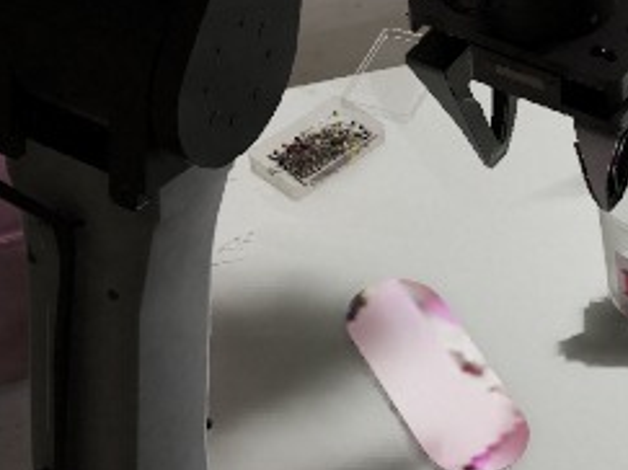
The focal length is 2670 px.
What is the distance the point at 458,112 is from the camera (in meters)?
1.14

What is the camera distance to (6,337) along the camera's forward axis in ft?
4.04

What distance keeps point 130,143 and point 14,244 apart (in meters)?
0.39

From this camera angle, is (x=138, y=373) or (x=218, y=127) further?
(x=138, y=373)

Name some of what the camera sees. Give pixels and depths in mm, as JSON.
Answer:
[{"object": "clear square container lid", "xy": [376, 83], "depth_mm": 1376}, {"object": "pink oval slab", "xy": [445, 388], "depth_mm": 1225}]

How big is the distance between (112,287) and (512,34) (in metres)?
0.28

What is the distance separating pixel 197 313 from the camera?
899mm

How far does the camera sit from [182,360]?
2.953 ft

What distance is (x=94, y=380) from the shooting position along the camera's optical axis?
2.902 feet

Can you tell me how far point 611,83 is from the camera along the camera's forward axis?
105.9 cm

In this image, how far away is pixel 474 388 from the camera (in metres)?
1.22

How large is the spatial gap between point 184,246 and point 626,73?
26.3 centimetres

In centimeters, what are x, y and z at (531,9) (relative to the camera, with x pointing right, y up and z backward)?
(8.7, 9.0, -106.6)

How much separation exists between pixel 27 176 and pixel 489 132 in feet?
1.13

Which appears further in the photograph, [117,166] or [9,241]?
[9,241]

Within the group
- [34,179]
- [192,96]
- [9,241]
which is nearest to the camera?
[192,96]

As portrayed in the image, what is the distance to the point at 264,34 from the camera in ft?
2.70

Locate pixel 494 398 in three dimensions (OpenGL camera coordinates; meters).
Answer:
(0.082, -0.075, -1.218)
